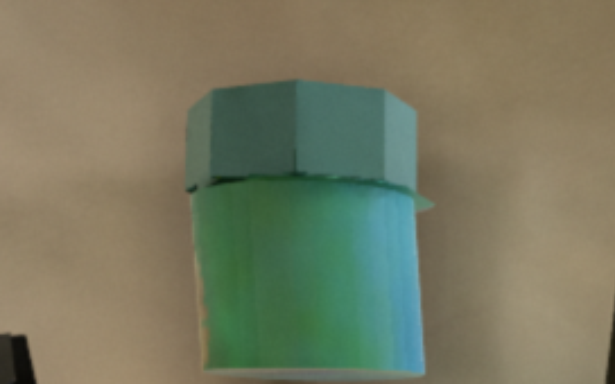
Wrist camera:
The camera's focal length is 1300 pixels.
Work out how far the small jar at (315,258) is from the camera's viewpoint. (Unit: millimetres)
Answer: around 145mm
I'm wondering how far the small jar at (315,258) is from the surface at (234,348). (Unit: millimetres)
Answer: around 14mm
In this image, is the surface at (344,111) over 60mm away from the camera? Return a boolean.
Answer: true
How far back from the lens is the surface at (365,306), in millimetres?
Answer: around 146mm
